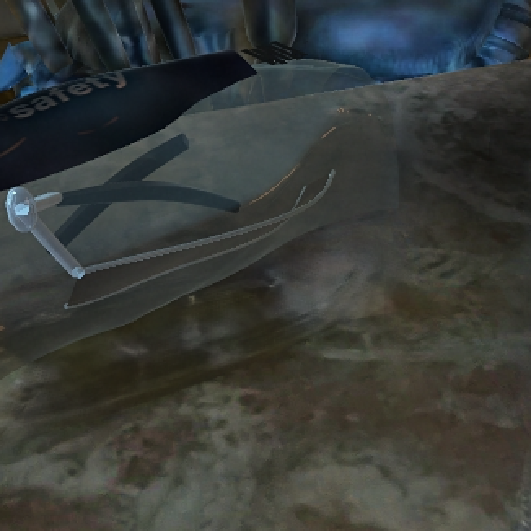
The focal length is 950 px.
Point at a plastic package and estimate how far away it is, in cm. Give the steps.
Pixel: (243, 168)
Edges: (57, 84), (163, 305)
Apparent size = sqrt((163 - 57)^2 + (305 - 84)^2) = 245 px
Actual size ≈ 6.1 cm
Distance = focal length * actual size / apparent size = 950 * 6.1 / 245 = 23.7 cm
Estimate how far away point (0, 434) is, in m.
0.227
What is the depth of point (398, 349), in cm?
25.6
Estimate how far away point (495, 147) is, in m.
0.349
